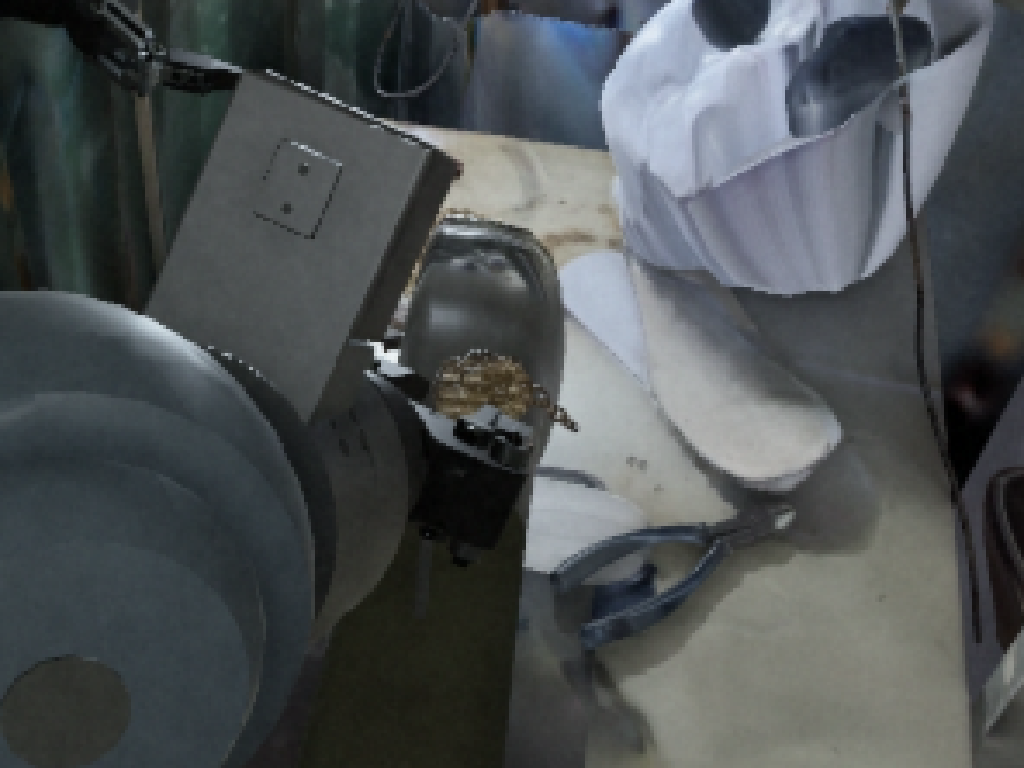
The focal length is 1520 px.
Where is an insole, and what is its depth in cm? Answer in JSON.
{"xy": [690, 320], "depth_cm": 100.9}
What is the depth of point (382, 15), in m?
1.124
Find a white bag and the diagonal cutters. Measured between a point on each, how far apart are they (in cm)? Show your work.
White bag: pixel (738, 77), depth ≈ 90.2 cm
Diagonal cutters: pixel (627, 620), depth ≈ 84.5 cm
Offset across the image ≈ 32.5 cm
Depth offset = 90.2 - 84.5 = 5.7 cm
Total distance = sqrt(offset across the image^2 + depth offset^2) = sqrt(32.5^2 + 5.7^2) = 33.0 cm
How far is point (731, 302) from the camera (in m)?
1.023
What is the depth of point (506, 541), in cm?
61.6
